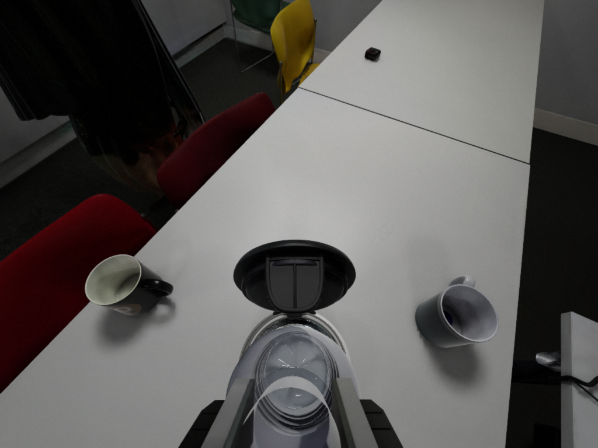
The scene depth at the yellow chair at pixel [285, 37] is 121.9 cm.
From the viewpoint of this photo, the mug at pixel [466, 317] is 45.6 cm away.
Depth-wise, of the spot at pixel [28, 300] and the spot at pixel [291, 21], the nearer is the spot at pixel [28, 300].
